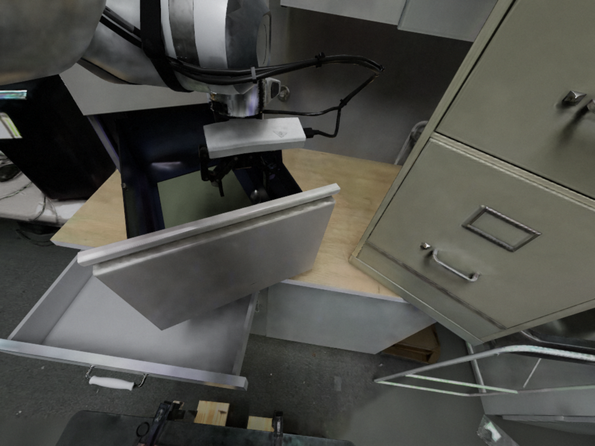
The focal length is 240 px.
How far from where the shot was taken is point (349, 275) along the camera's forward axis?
2.289 feet

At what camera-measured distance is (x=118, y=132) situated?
53.5 cm

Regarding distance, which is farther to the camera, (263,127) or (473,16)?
(473,16)

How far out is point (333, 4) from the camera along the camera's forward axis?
72.6 centimetres

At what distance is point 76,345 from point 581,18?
3.615 ft

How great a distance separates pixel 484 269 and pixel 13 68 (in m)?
0.616

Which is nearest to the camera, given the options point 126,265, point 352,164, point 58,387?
point 126,265

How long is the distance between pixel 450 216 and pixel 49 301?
98.9cm

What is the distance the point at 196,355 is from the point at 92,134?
3.010 feet

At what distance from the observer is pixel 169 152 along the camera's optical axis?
682mm

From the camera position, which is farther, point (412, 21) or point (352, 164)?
point (352, 164)

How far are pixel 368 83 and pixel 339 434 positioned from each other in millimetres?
1473

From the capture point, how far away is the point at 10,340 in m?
0.530

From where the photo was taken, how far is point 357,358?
4.479ft

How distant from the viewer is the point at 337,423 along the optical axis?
1175 millimetres

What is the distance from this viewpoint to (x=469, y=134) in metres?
0.355

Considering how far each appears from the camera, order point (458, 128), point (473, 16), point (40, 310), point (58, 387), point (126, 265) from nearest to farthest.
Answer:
point (126, 265) < point (458, 128) < point (40, 310) < point (473, 16) < point (58, 387)

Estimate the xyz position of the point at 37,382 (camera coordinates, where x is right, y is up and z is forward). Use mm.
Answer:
(-1248, -768, 1136)

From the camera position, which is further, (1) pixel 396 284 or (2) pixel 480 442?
(2) pixel 480 442

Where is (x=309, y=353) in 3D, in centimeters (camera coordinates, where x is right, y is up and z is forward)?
(7.1, -74.8, 135.2)

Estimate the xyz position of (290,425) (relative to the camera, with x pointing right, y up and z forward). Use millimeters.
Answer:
(-35, -982, 1148)

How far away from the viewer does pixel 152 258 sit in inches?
13.03

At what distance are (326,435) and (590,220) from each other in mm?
1337
